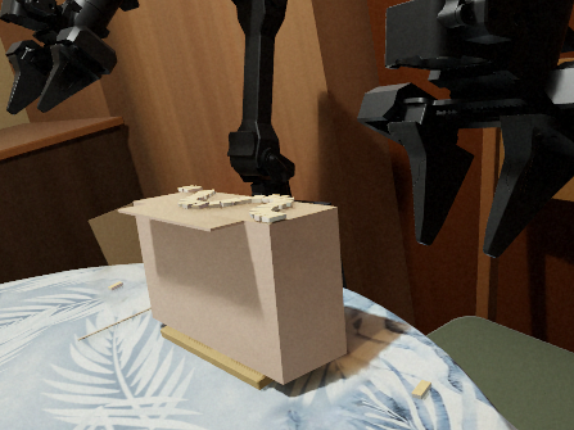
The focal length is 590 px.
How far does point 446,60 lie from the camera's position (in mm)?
323

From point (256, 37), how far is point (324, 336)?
592 mm

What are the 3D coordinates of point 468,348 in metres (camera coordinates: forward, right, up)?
(1.054, 0.328, -0.242)

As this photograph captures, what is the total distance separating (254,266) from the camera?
1.716ft

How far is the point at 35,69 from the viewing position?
0.796 metres

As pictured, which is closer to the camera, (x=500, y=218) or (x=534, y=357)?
(x=500, y=218)

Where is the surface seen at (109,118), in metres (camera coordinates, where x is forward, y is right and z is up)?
(1.734, -0.508, 0.276)

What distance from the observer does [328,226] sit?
541 millimetres

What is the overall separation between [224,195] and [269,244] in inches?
7.17

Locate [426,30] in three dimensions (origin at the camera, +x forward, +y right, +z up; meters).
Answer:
(0.297, 0.071, 0.093)

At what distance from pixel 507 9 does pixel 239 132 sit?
72.3 centimetres

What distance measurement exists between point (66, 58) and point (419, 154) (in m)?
0.500

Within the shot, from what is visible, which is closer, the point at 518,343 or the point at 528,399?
the point at 528,399

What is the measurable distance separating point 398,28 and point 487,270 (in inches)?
35.64

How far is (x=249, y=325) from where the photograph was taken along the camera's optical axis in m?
0.547

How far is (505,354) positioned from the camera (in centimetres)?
101.2

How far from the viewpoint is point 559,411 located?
33.60 inches

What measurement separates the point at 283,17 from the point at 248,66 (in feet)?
0.321

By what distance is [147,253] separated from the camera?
0.685 meters

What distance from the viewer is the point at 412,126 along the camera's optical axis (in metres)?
0.361

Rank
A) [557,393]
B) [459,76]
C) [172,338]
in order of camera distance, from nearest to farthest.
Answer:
[459,76]
[172,338]
[557,393]

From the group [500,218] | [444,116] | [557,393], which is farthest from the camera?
[557,393]

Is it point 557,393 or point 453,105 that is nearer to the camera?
point 453,105
